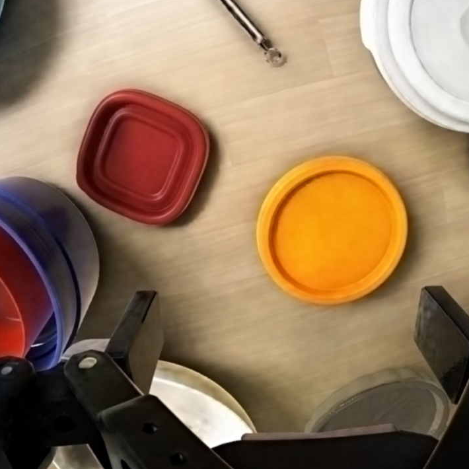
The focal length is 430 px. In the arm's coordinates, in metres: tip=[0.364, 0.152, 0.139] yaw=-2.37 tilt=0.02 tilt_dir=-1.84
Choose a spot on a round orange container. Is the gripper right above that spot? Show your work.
Round orange container: pixel (318, 203)
Going straight down, the gripper lands at: (275, 235)
Gap right in the image: about 0.021 m
Gap up in the image: about 0.016 m
Image right, in the arm's axes = (cos(yaw), sin(yaw)) = (cos(-2.37), sin(-2.37)) = (-0.717, -0.697)
Image up, in the arm's axes = (-sin(yaw), cos(yaw)) = (0.697, -0.717)
Move = gap right * image right + gap up * image up = 0.021 * (-0.717, -0.697) + 0.016 * (0.697, -0.717) = (-0.004, -0.026) m
Goal = tip + move = (0.364, 0.152) + (-0.004, -0.026) = (0.360, 0.126) m
Distance to move = sqrt((-0.004)^2 + (-0.026)^2) = 0.026 m
Lined up (within 0.02 m)? 0.026 >= 0.02, so no
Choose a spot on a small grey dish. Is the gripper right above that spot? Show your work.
Small grey dish: pixel (421, 403)
Going straight down, the gripper lands at: (275, 235)
Gap right in the image: about 0.112 m
Gap up in the image: about -0.138 m
Image right, in the arm's axes = (cos(yaw), sin(yaw)) = (cos(-2.37), sin(-2.37)) = (-0.717, -0.697)
Image up, in the arm's axes = (-sin(yaw), cos(yaw)) = (0.697, -0.717)
Move = gap right * image right + gap up * image up = 0.112 * (-0.717, -0.697) + (-0.138) * (0.697, -0.717) = (-0.176, 0.021) m
Goal = tip + move = (0.364, 0.152) + (-0.176, 0.021) = (0.188, 0.173) m
Distance to move = sqrt((-0.176)^2 + 0.021^2) = 0.177 m
Lined up (within 0.02 m)? 0.177 >= 0.02, so no
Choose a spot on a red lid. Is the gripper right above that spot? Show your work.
Red lid: pixel (127, 138)
Going straight down, the gripper lands at: (275, 235)
Gap right in the image: about -0.078 m
Gap up in the image: about 0.047 m
Image right, in the arm's axes = (cos(yaw), sin(yaw)) = (cos(-2.37), sin(-2.37)) = (-0.717, -0.697)
Image up, in the arm's axes = (-sin(yaw), cos(yaw)) = (0.697, -0.717)
Move = gap right * image right + gap up * image up = -0.078 * (-0.717, -0.697) + 0.047 * (0.697, -0.717) = (0.089, 0.021) m
Goal = tip + move = (0.364, 0.152) + (0.089, 0.021) = (0.453, 0.173) m
Distance to move = sqrt(0.089^2 + 0.021^2) = 0.091 m
Lined up (within 0.02 m)? 0.091 >= 0.02, so no
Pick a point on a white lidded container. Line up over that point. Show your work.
White lidded container: pixel (458, 2)
Going straight down, the gripper lands at: (275, 235)
Gap right in the image: about 0.065 m
Gap up in the image: about 0.108 m
Image right, in the arm's axes = (cos(yaw), sin(yaw)) = (cos(-2.37), sin(-2.37)) = (-0.717, -0.697)
Image up, in the arm's axes = (-sin(yaw), cos(yaw)) = (0.697, -0.717)
Move = gap right * image right + gap up * image up = 0.065 * (-0.717, -0.697) + 0.108 * (0.697, -0.717) = (0.029, -0.123) m
Goal = tip + move = (0.364, 0.152) + (0.029, -0.123) = (0.393, 0.029) m
Distance to move = sqrt(0.029^2 + (-0.123)^2) = 0.126 m
Lined up already (within 0.02 m)? 0.126 >= 0.02, so no
